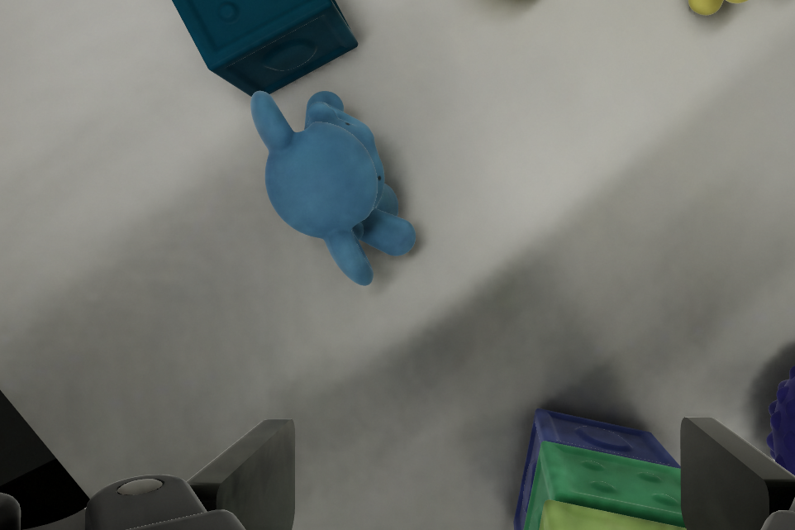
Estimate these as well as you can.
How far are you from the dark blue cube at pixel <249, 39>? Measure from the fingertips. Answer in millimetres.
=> about 188 mm
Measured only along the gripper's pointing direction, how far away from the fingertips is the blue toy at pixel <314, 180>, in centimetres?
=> about 7.7 cm
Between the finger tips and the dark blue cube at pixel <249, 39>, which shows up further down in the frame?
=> the finger tips
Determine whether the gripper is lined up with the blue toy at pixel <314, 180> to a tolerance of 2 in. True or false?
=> false
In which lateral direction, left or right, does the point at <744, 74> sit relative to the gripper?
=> right
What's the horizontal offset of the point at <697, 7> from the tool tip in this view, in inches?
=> right 3.8 in
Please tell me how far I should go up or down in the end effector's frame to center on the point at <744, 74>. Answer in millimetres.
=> up 123 mm
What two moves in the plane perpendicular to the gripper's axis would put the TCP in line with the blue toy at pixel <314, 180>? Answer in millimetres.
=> left 56 mm, up 65 mm
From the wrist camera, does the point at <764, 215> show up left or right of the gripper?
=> right
